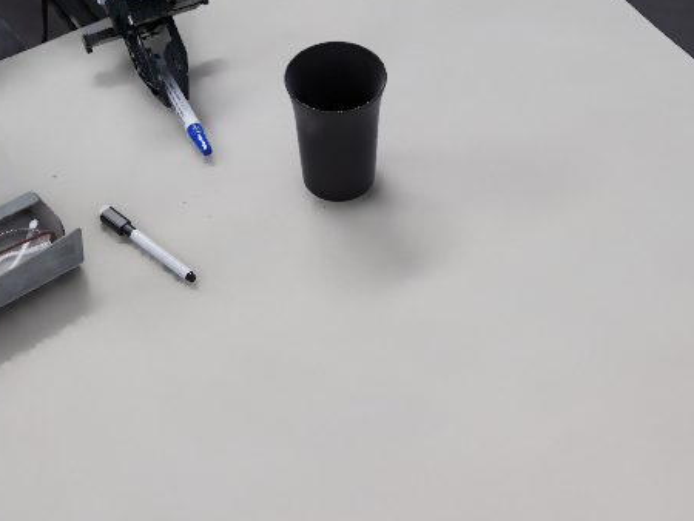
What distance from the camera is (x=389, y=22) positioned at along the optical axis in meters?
2.478

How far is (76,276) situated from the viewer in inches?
89.82

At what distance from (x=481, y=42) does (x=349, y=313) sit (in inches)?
13.35

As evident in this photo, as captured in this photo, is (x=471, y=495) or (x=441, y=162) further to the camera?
(x=441, y=162)

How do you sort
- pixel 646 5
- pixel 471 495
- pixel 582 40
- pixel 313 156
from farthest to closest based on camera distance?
pixel 646 5 → pixel 582 40 → pixel 313 156 → pixel 471 495

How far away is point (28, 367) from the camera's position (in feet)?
7.274

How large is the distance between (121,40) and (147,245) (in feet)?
0.854

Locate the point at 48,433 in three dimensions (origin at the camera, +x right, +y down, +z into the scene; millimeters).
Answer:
(-235, 137, 2171)

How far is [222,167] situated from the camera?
2.362m

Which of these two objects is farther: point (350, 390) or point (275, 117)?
point (275, 117)

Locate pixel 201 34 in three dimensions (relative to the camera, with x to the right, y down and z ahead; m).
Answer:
(-0.131, -0.203, 2.472)

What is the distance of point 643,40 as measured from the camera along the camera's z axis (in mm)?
2452

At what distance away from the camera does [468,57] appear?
244.5cm

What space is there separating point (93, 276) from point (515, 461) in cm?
39.6

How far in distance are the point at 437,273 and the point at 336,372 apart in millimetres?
133

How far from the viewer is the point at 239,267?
7.494 ft

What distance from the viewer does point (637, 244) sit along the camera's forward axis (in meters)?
2.292
